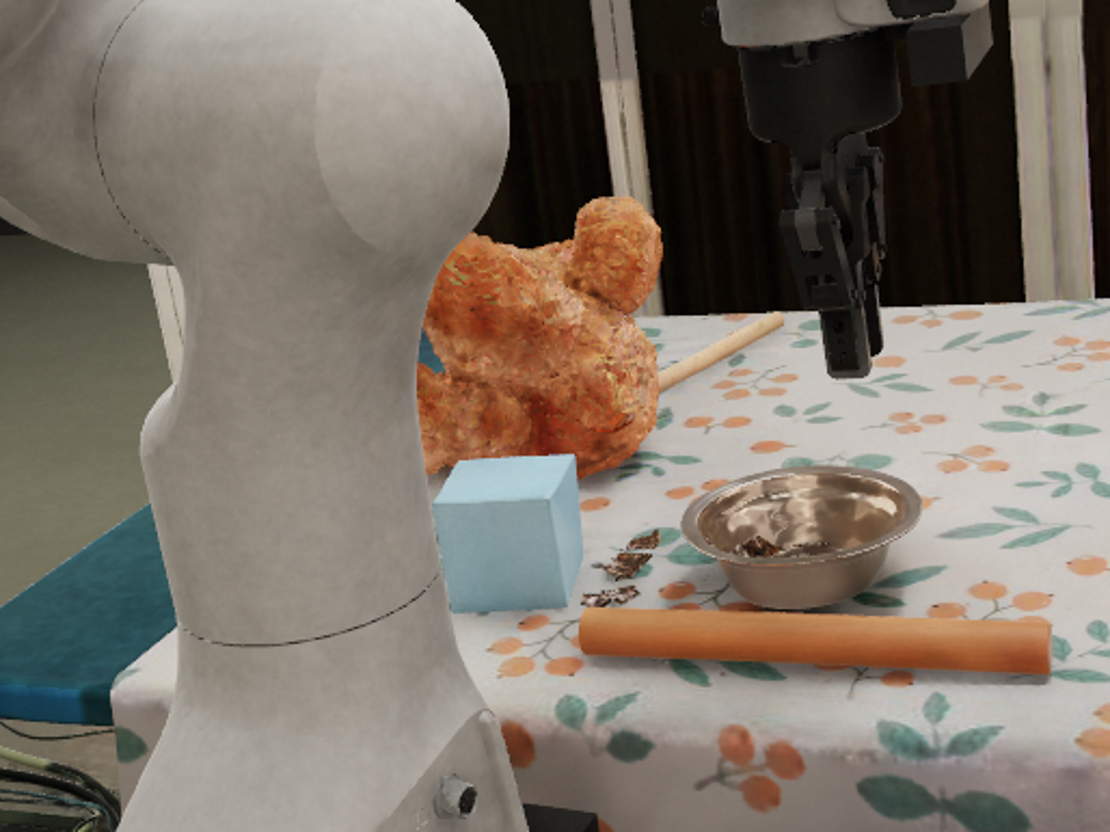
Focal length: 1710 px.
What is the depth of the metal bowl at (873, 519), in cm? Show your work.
Physical span ≈ 12.0 cm
Edges: (693, 548), (915, 526)
Span in pixels = √((915 - 693)² + (548 - 526)²) = 223 px
Depth = focal length · physical span / span in pixels = 1710 · 12.0 / 223 = 92.0 cm
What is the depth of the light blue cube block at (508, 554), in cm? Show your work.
Physical span ≈ 9.5 cm
Edges: (503, 458), (512, 611)
Span in pixels = √((512 - 503)² + (611 - 458)²) = 153 px
Depth = focal length · physical span / span in pixels = 1710 · 9.5 / 153 = 106.2 cm
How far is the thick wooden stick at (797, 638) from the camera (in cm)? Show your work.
Physical span ≈ 24.3 cm
Edges: (578, 631), (1051, 648)
Span in pixels = √((1051 - 578)² + (648 - 631)²) = 473 px
Depth = focal length · physical span / span in pixels = 1710 · 24.3 / 473 = 87.8 cm
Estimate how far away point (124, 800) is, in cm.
100.1
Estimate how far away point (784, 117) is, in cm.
81.7
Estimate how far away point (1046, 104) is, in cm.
160.5
